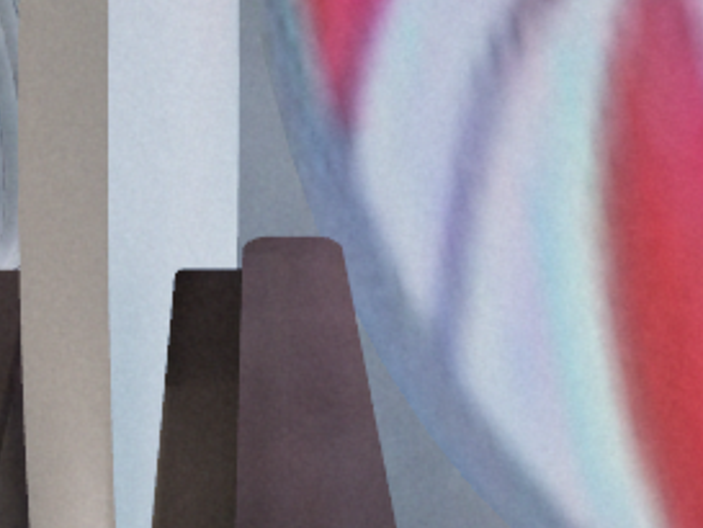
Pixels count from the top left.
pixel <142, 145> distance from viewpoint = 82 mm
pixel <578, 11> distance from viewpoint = 124 mm
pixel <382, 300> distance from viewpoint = 160 mm
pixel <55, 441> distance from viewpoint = 71 mm
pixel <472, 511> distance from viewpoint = 326 mm
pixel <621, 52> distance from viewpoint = 121 mm
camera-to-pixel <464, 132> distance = 141 mm
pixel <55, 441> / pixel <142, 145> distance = 16 mm
